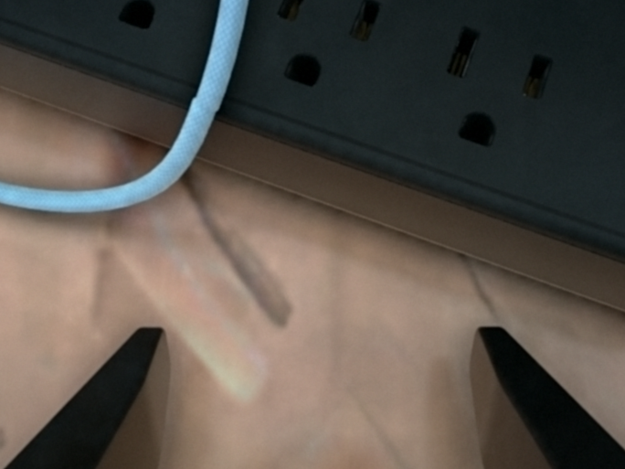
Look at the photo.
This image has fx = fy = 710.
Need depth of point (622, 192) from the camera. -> 4.3 in
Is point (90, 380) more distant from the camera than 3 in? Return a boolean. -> true
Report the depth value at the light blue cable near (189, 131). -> 4.4 in
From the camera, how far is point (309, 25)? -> 4.7 in
